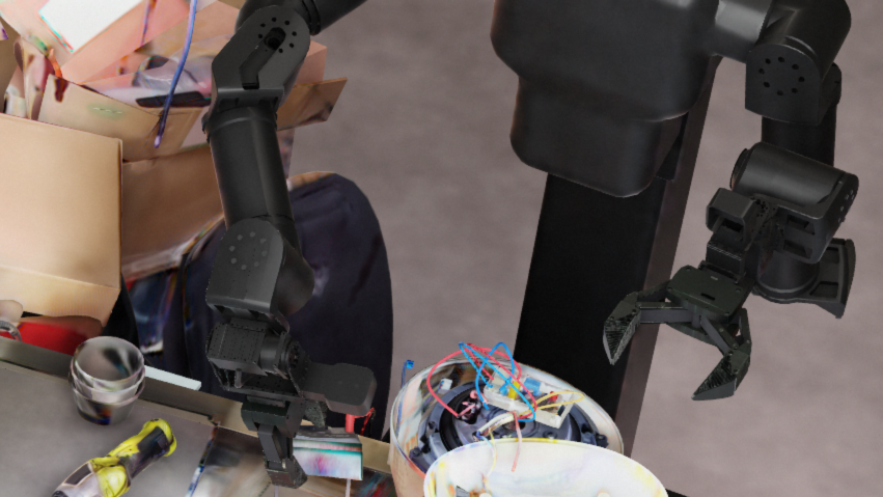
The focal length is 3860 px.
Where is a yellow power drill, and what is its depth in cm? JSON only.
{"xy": [116, 471], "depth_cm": 445.7}
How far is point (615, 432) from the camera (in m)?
4.456
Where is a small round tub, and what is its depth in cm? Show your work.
Pixel: (116, 354)
Edge pixels: (74, 363), (143, 363)
Span in the image = 143 - 74 = 69 px
Physical span: about 8.1 cm
Distance = focal length * physical span / span in the image = 3860 * 8.1 / 69 = 453.1 cm
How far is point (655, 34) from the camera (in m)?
4.346
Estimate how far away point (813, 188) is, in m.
4.232
